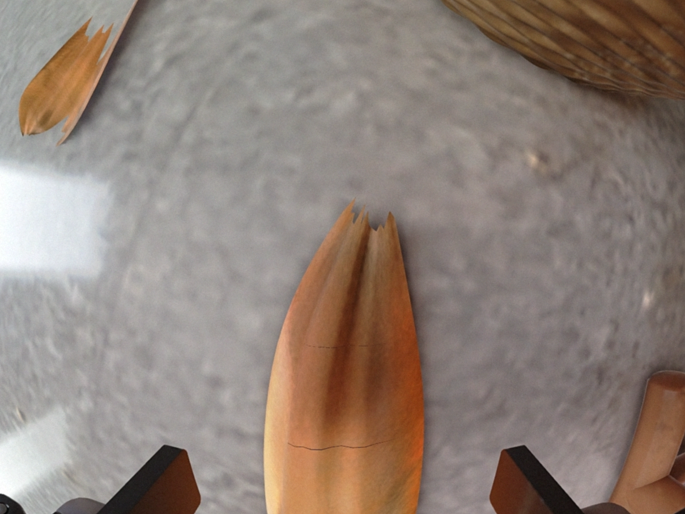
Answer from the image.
The z-distance from the camera to the golden-orange husk at pixel [364, 381] is 119 mm.
Seen from the camera, pixel [574, 79] lies at a depth of 124 mm.
The distance from the golden-orange husk at pixel [364, 381] to pixel [574, 79] is 192 mm.
